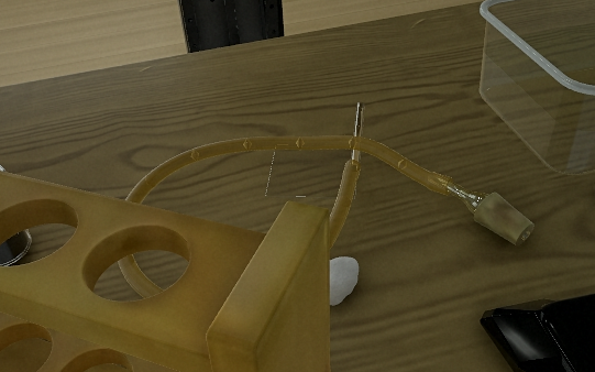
### So how much further back is the spot at column 554, row 282 than the spot at column 317, row 238, then in meters? Roughly is fine. Leave out the unit.
0.17

### what depth is the yellow rubber tube at column 368, row 146 at
[meters] Roughly is fine. Leave out the unit.
0.38

### From this vantage point, how far off is the spot at column 377, row 357 in meters? Roughly is fine. Leave out the unit.
0.29

### In this picture, how far from the camera is the spot at column 135, row 294 in meters? Roughly is fine. Leave out the unit.
0.32

### Camera-to-spot at column 366, row 226 range in meters? Roughly is fine. Leave out the unit.
0.35

